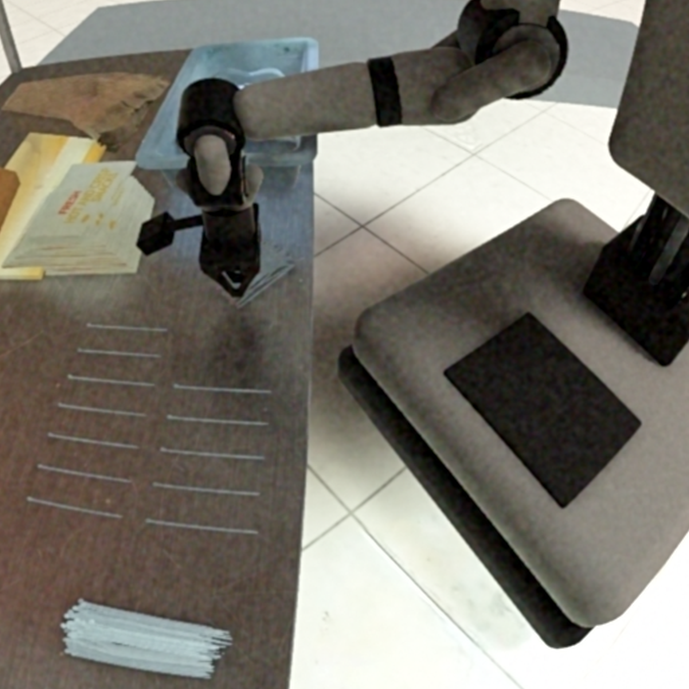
In this picture, how far from the camera is point (78, 121) in m? 0.886
So how far is point (46, 152) from the brown crumpled sheet at (128, 101) in m? 0.205
Figure out the depth difference between point (46, 152) and the closer point (27, 271)
(in m) 0.193
Need depth of the brown crumpled sheet at (128, 101) from the camera. (in m) 0.911
What's the distance from my viewpoint to point (639, 502) in m? 0.477
Of point (108, 212) and point (678, 504), which lies nearer to the camera? point (678, 504)
